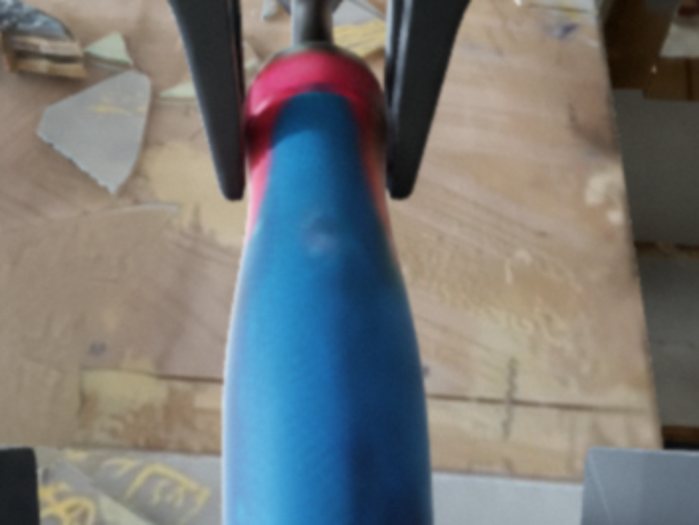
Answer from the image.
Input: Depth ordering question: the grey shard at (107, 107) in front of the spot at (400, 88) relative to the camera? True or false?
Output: False.
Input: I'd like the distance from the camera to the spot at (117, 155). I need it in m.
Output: About 0.376 m.
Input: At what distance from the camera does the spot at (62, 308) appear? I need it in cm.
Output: About 33.9 cm.
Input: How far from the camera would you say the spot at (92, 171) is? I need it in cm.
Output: About 37.1 cm.
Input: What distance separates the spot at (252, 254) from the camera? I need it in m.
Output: About 0.155 m.
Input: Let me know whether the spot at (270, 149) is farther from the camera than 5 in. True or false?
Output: True.
